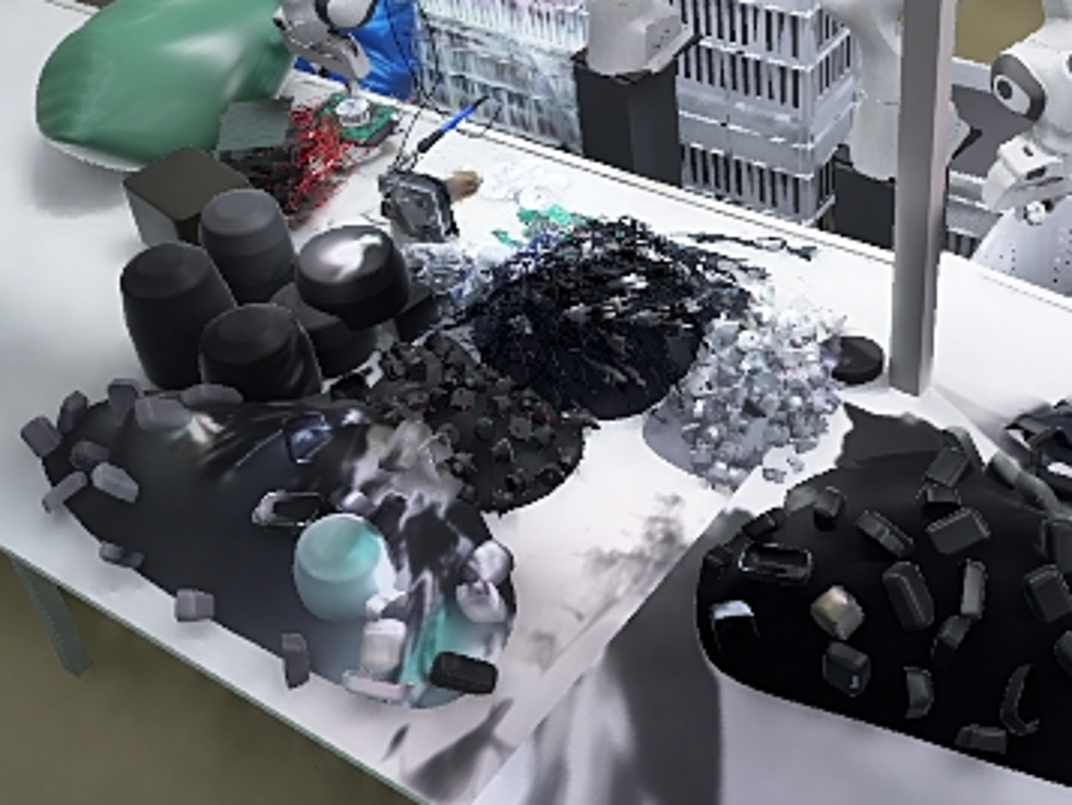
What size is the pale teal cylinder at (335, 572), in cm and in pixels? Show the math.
Real size ≈ 13.9 cm
Edge pixels: (303, 605), (378, 530)
Size in the image = √((378 − 303)² + (605 − 530)²) = 106 px
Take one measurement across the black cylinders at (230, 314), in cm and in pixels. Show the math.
Real size ≈ 42.9 cm
Edge pixels: (141, 363), (384, 231)
Size in the image = √((384 − 141)² + (363 − 231)²) = 277 px
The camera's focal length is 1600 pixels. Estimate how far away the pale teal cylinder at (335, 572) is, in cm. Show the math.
Distance from the camera = focal length × real size / size in the image = 1600 × 13.9 / 106 = 209.8 cm
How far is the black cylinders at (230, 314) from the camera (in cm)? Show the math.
Distance from the camera = focal length × real size / size in the image = 1600 × 42.9 / 277 = 247.8 cm
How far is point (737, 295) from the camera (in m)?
2.459
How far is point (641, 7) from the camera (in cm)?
300.2
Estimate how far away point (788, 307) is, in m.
2.449
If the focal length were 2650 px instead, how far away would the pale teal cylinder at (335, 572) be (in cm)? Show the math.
Distance from the camera = focal length × real size / size in the image = 2650 × 13.9 / 106 = 347.5 cm
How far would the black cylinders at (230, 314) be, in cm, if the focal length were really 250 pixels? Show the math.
Distance from the camera = focal length × real size / size in the image = 250 × 42.9 / 277 = 38.7 cm
